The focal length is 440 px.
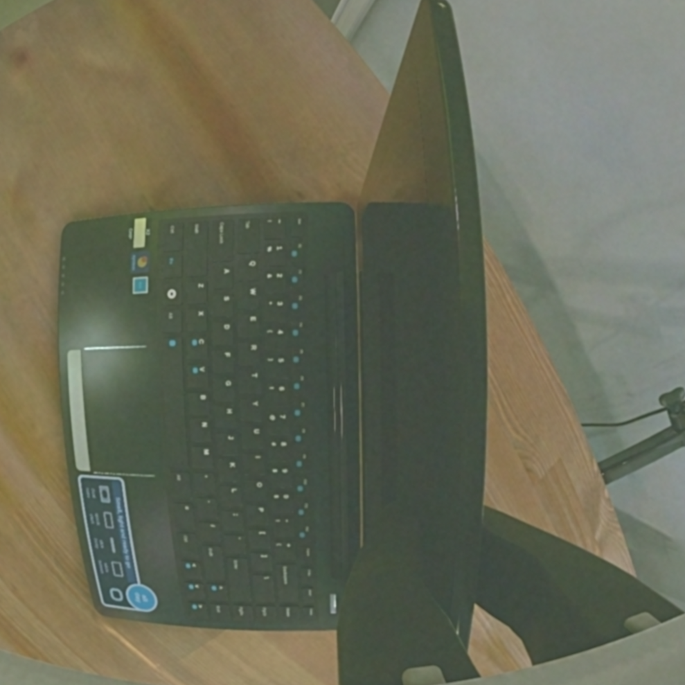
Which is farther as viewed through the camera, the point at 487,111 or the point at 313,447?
the point at 487,111

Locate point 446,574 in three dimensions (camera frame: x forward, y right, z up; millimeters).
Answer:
(88, 24, -52)

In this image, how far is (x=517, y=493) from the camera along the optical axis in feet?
1.275

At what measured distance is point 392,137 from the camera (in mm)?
144

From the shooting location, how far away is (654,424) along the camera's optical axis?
2.185 ft

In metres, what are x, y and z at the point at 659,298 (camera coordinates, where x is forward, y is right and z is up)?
(0.534, 0.464, 0.068)

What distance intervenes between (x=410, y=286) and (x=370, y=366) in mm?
102

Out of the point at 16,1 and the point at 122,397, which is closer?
the point at 122,397

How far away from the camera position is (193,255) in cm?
26.5

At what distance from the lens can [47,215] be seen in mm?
267

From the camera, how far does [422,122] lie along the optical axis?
102 mm

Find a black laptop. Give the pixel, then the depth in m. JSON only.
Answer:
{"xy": [267, 469], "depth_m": 0.268}

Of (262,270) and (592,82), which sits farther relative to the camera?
(592,82)

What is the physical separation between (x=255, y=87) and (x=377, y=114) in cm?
10.6

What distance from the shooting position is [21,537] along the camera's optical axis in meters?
0.251

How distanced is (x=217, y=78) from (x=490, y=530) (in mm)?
363

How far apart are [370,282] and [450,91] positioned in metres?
0.139

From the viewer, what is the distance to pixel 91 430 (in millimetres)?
261
